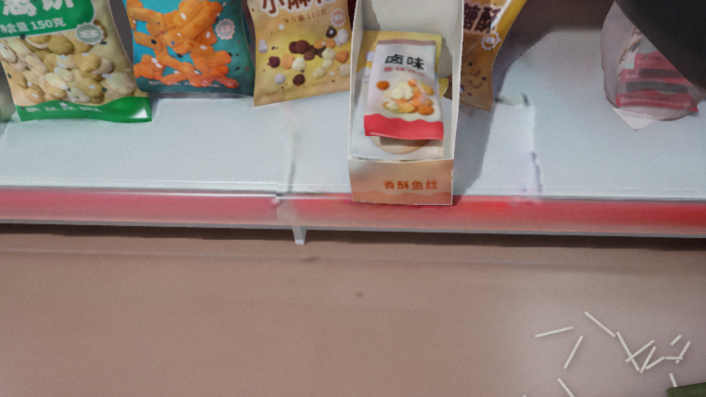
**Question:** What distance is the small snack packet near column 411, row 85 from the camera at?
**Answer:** 67.3 cm

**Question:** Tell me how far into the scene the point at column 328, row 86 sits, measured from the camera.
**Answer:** 81.8 cm

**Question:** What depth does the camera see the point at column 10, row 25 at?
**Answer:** 73.0 cm

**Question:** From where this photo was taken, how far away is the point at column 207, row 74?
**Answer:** 77.3 cm

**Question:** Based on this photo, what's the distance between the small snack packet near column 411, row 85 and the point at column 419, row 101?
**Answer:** 1.9 cm

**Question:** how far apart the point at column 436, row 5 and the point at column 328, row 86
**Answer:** 16.9 cm

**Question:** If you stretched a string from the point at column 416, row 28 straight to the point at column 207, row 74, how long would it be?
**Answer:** 24.4 cm

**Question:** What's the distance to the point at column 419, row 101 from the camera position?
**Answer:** 66.9 cm

